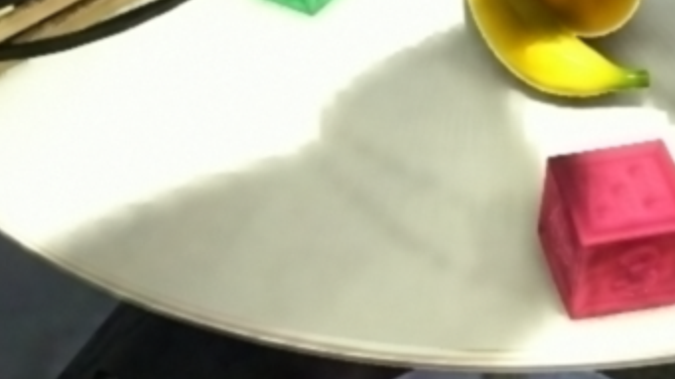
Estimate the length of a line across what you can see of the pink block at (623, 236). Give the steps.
Actual size ≈ 7.5 cm
Edges: (609, 146), (635, 311)
Size in pixels = √((635 - 609)² + (311 - 146)²) = 167 px
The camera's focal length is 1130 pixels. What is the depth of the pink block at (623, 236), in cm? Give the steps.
Distance = focal length · actual size / size in pixels = 1130 · 7.5 / 167 = 50.7 cm
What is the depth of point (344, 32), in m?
0.69
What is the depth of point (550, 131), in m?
0.61
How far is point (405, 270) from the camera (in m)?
0.55
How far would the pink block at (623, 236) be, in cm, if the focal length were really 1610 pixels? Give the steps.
Distance = focal length · actual size / size in pixels = 1610 · 7.5 / 167 = 72.3 cm
